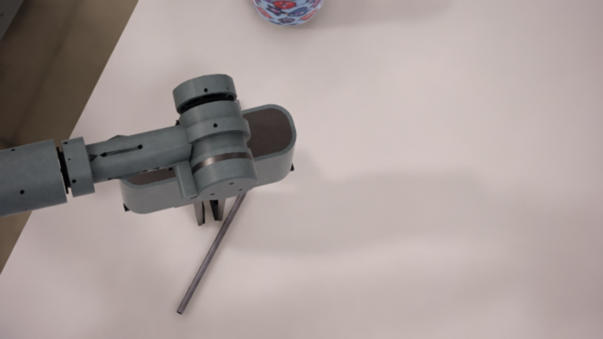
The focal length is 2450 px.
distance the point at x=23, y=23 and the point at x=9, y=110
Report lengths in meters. 0.13
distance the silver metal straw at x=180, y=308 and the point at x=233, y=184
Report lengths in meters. 0.32
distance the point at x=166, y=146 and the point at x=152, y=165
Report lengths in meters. 0.02
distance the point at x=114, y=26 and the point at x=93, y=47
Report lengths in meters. 0.04
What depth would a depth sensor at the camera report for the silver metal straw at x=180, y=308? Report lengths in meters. 2.27
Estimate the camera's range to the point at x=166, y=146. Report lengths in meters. 1.97
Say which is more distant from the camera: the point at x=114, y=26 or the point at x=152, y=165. point at x=114, y=26
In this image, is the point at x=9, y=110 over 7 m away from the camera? no
